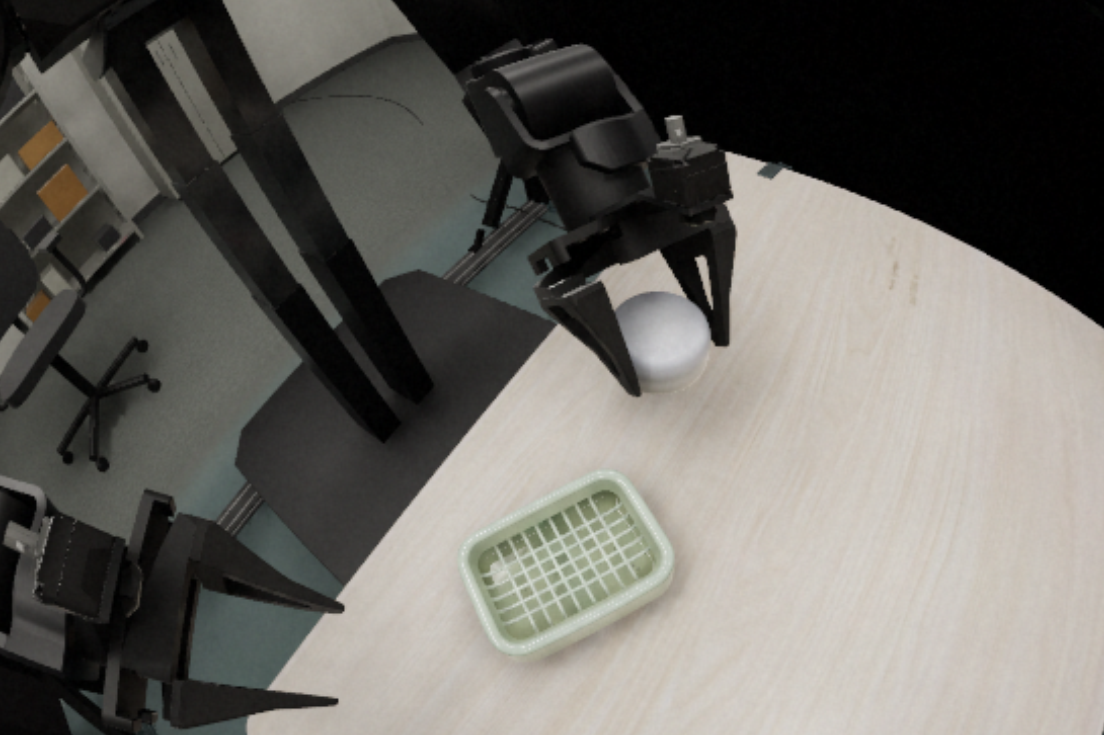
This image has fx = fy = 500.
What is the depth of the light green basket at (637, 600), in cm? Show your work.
Actual span ≈ 12.1 cm
Opposite edges: (476, 612), (656, 518)
Apparent span = √((656 - 476)² + (612 - 518)²) = 203 px
Depth = focal length × actual span / apparent span = 500 × 12.1 / 203 = 29.8 cm
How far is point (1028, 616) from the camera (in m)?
0.214
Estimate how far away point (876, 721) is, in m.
0.220
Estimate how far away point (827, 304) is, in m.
0.385
